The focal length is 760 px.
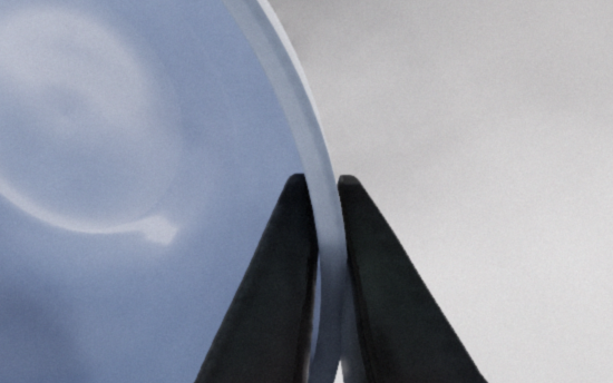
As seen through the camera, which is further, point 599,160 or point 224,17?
point 599,160

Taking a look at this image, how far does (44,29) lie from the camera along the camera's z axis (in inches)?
5.77

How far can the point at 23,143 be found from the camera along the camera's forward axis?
6.27 inches

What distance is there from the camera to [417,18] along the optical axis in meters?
0.168

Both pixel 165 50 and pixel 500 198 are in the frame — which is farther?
pixel 500 198

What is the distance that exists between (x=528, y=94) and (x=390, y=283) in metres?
0.095

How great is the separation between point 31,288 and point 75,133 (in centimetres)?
3.9

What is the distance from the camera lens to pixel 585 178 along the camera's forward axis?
0.177 meters

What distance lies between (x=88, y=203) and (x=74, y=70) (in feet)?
0.099

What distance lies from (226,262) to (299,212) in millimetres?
55

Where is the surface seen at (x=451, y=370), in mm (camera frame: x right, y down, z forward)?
(15, 18, 81)

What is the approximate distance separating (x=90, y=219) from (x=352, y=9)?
7.5cm

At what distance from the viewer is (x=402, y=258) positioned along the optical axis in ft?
0.311

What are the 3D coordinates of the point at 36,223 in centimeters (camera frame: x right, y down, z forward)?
(-6.0, 0.7, 16.7)

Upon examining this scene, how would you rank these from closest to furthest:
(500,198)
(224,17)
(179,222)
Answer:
(224,17) → (179,222) → (500,198)

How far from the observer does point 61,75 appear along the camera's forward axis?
150 mm

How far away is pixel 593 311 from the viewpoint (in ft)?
0.629

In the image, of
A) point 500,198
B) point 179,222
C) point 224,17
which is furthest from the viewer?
point 500,198

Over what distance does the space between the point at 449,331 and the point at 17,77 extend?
108 millimetres

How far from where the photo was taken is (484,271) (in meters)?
0.193

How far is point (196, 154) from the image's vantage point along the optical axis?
0.151 meters

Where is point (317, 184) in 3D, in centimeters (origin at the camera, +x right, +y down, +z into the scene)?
(0.1, -0.1, 9.1)
